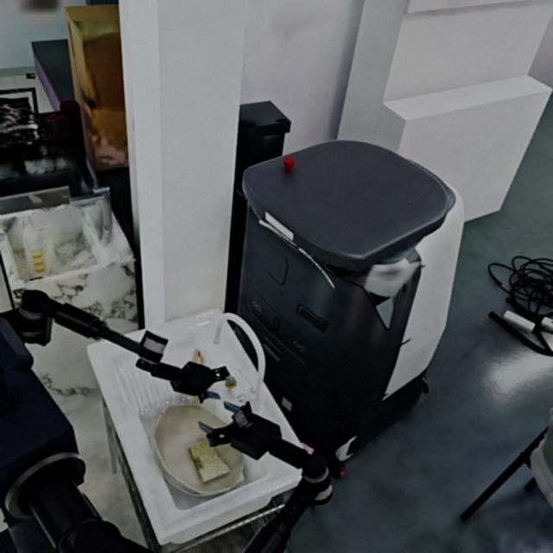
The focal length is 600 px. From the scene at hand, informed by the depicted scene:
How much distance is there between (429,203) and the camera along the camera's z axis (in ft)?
6.014

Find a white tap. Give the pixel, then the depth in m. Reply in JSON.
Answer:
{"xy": [253, 396], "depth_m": 1.772}

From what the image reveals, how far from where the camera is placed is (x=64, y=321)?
166.5cm

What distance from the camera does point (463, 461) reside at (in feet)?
7.753

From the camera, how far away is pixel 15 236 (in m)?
2.410

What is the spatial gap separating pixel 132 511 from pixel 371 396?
1.060 meters

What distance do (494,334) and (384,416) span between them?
0.937 metres

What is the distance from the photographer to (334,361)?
1926mm

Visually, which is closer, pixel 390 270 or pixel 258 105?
pixel 390 270

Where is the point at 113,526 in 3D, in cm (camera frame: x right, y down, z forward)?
(-30.2, 46.4, 110.8)

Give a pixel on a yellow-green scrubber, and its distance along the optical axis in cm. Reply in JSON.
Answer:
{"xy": [208, 468], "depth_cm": 183.7}

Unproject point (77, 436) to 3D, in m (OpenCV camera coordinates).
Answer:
(-0.853, 0.686, 2.559)

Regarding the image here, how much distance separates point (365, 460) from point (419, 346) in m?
0.535

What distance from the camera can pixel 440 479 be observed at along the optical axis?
2.292 m

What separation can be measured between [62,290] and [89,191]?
65.7cm

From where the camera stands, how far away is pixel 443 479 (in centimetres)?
229.4

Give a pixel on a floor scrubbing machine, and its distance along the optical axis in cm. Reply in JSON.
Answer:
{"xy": [361, 280], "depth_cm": 169.6}

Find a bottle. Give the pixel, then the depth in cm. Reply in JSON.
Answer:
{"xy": [33, 238], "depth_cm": 217.9}

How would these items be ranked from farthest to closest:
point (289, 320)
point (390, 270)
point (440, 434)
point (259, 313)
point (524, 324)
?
1. point (524, 324)
2. point (440, 434)
3. point (259, 313)
4. point (289, 320)
5. point (390, 270)

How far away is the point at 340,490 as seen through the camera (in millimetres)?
2215

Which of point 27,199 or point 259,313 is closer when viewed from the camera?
point 259,313

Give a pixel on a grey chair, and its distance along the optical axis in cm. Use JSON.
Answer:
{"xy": [545, 457], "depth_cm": 182.7}
